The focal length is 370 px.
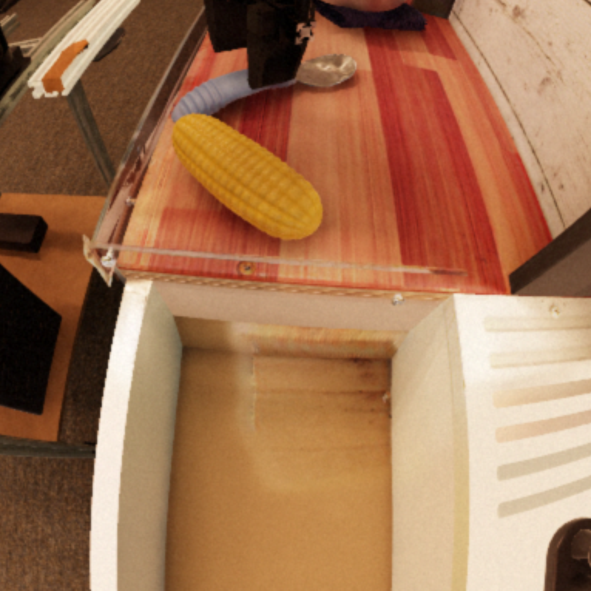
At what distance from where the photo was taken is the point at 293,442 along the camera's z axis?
23.4 cm

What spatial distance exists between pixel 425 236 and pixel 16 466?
2.629 feet

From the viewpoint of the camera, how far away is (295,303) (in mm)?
187

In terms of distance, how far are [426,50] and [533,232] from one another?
0.642 ft

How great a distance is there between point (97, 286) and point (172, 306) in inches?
23.72

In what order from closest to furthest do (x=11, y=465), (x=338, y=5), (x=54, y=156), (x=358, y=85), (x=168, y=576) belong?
(x=168, y=576)
(x=358, y=85)
(x=338, y=5)
(x=11, y=465)
(x=54, y=156)

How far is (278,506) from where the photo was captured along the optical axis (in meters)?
0.214

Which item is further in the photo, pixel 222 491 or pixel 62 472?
pixel 62 472

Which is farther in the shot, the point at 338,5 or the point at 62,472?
the point at 62,472

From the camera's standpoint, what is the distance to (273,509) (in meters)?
0.213

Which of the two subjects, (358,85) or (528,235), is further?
(358,85)

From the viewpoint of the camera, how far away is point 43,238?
539mm

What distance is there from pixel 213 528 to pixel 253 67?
0.265 m

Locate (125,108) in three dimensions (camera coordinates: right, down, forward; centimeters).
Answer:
(-50.4, -53.0, 90.7)

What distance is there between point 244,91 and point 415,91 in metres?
0.129

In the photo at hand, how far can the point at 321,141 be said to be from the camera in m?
0.200

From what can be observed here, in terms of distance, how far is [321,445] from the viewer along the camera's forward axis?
0.769 ft

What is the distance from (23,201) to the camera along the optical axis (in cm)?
56.7

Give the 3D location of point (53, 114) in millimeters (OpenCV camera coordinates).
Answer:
(-766, -534, 885)

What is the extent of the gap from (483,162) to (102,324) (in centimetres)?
69.9

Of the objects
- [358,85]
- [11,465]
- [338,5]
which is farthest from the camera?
[11,465]

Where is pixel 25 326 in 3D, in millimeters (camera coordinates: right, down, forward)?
(-347, 51, 392)

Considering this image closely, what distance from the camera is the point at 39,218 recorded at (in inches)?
20.36
